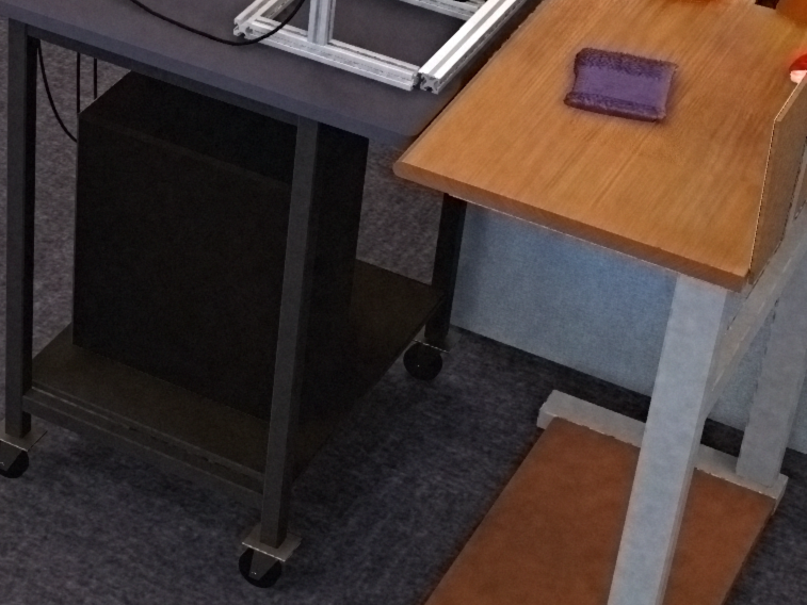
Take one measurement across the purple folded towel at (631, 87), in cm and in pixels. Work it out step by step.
Real size ≈ 9.3 cm
Edge pixels: (575, 75), (668, 95)
Size in pixels = √((668 − 575)² + (95 − 75)²) = 95 px
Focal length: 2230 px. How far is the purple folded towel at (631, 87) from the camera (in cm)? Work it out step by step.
Distance = focal length × real size / size in pixels = 2230 × 9.3 / 95 = 218.3 cm
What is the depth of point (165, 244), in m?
2.601
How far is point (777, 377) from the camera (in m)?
2.701
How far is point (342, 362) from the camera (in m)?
2.760
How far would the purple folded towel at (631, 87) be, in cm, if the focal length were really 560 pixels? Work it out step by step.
Distance = focal length × real size / size in pixels = 560 × 9.3 / 95 = 54.8 cm
